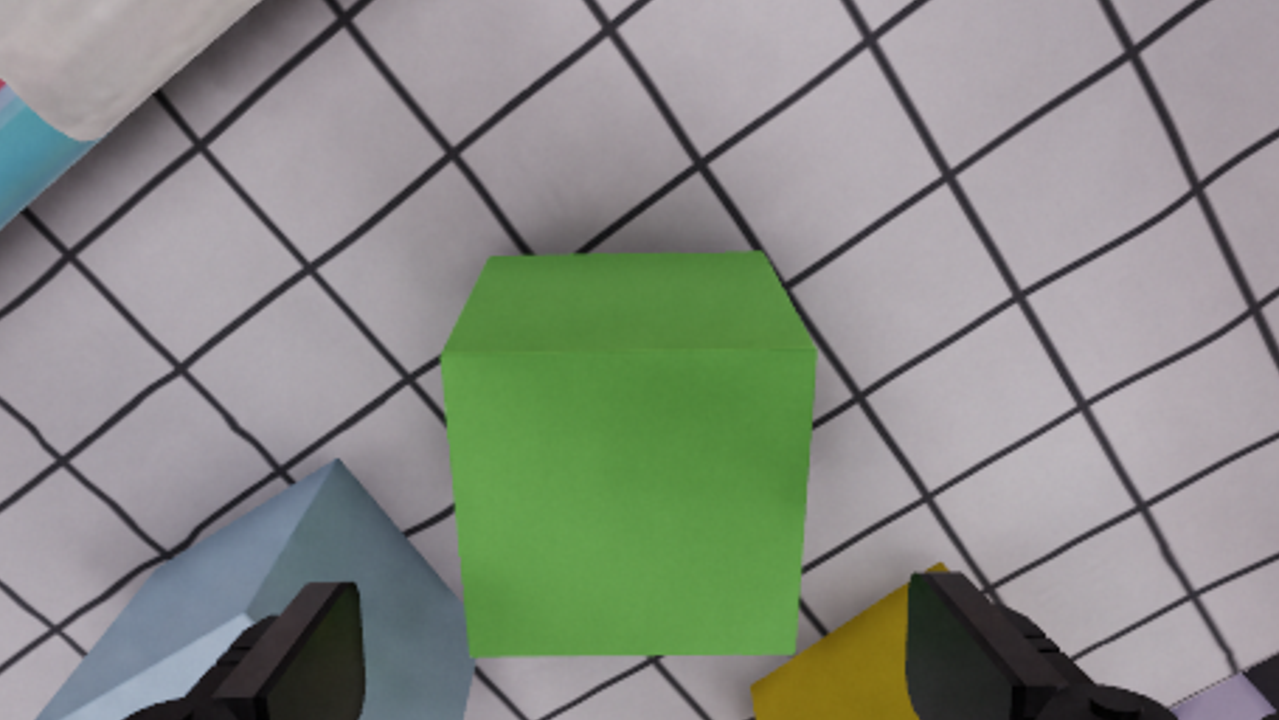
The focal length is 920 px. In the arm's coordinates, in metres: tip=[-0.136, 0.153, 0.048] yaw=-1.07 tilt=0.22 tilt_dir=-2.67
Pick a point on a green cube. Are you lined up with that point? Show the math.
Green cube: at (670, 482)
Where the gripper would land: (630, 505)
Error right in the image ≈ 0.007 m
Error up in the image ≈ 0.005 m
Image right, in the arm's axes = (cos(yaw), sin(yaw)) = (cos(-1.07), sin(-1.07)) = (0.480, -0.877)
Image up, in the arm's axes = (-sin(yaw), cos(yaw)) = (0.877, 0.480)
Move = error right · image right + error up · image up = 0.007 · (0.480, -0.877) + 0.005 · (0.877, 0.480) = (0.008, -0.004) m
New position = tip + move = (-0.136, 0.153) + (0.008, -0.004) = (-0.128, 0.149) m
Length of the move = √(0.008² + (-0.004)²) = 0.009 m
Lined up (within 0.02 m)? 0.009 < 0.02, so yes
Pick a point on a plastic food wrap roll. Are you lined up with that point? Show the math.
Plastic food wrap roll: at (74, 9)
Where the gripper would land: (630, 505)
Error right in the image ≈ -0.103 m
Error up in the image ≈ 0.093 m
Image right, in the arm's axes = (cos(yaw), sin(yaw)) = (cos(-1.07), sin(-1.07)) = (0.480, -0.877)
Image up, in the arm's axes = (-sin(yaw), cos(yaw)) = (0.877, 0.480)
Move = error right · image right + error up · image up = -0.103 · (0.480, -0.877) + 0.093 · (0.877, 0.480) = (0.032, 0.135) m
New position = tip + move = (-0.136, 0.153) + (0.032, 0.135) = (-0.104, 0.288) m
Length of the move = √(0.032² + 0.135²) = 0.139 m
Lined up (within 0.02 m)? 0.139 ≥ 0.02, so no
